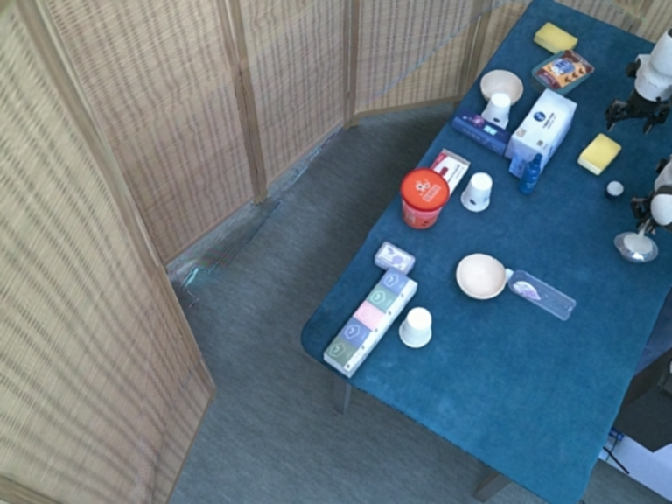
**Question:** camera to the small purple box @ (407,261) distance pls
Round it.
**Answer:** Maybe 170 cm.

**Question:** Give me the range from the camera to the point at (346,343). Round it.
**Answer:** 158 cm or so.

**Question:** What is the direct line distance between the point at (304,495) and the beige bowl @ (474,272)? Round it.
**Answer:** Somewhere around 97 cm.

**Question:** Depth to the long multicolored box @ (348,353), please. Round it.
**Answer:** The long multicolored box @ (348,353) sits about 157 cm away.

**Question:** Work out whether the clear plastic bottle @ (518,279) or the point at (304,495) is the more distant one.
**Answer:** The point at (304,495) is deeper.

